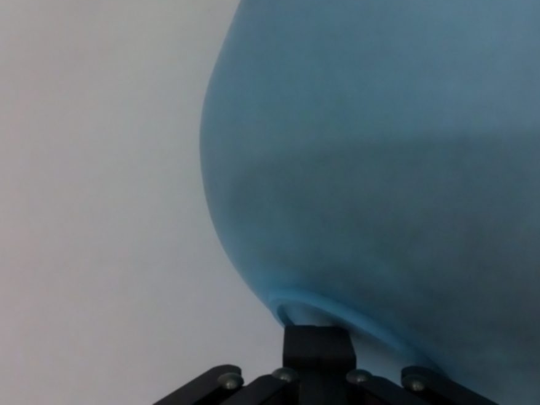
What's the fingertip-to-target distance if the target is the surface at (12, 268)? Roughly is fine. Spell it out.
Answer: Eleven inches.
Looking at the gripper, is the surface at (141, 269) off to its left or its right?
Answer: Left.
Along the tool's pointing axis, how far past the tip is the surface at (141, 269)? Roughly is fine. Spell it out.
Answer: Seven inches.
